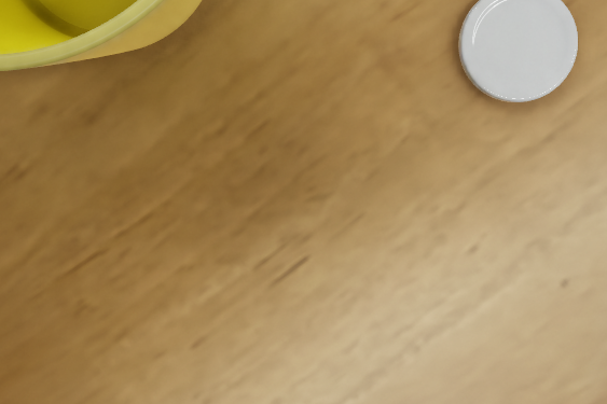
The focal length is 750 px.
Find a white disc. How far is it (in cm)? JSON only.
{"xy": [530, 33], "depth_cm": 18.7}
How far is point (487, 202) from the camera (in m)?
0.19
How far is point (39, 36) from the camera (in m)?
0.17
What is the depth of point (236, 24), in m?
0.19
